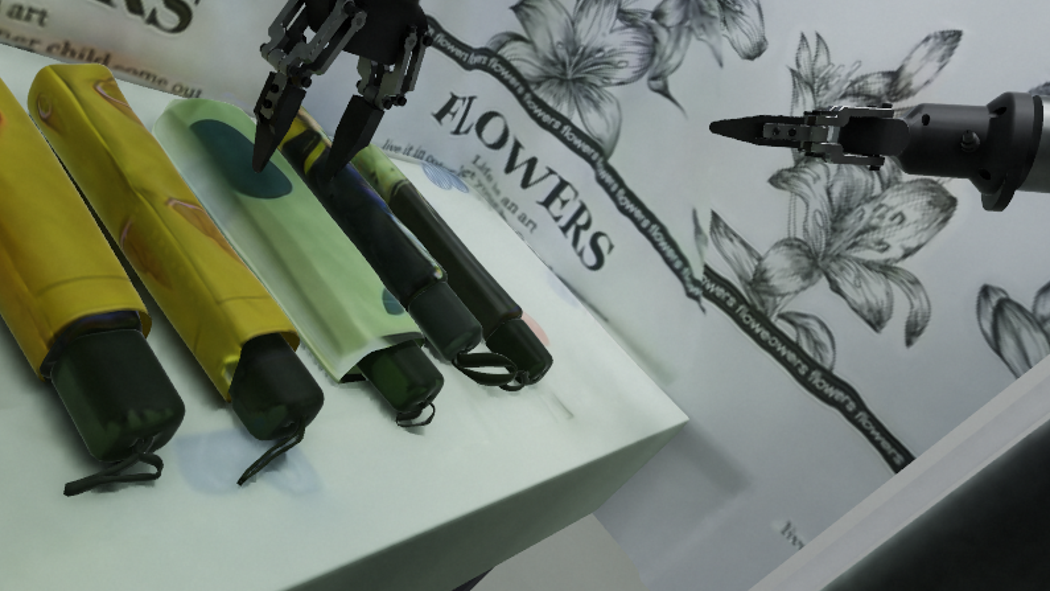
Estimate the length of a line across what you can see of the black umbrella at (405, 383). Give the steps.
Physical size ~ 3.7 cm
Opposite edges: (384, 398), (434, 363)
Apparent size = sqrt((434 - 384)**2 + (398 - 363)**2) = 61 px
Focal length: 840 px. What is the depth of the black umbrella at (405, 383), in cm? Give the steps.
Distance from the camera = focal length * physical size / apparent size = 840 * 3.7 / 61 = 51.0 cm
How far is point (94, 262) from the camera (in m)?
0.368
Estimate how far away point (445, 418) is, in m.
0.542
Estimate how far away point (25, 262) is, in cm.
35.5
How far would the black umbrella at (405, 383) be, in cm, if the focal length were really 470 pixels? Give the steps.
Distance from the camera = focal length * physical size / apparent size = 470 * 3.7 / 61 = 28.5 cm
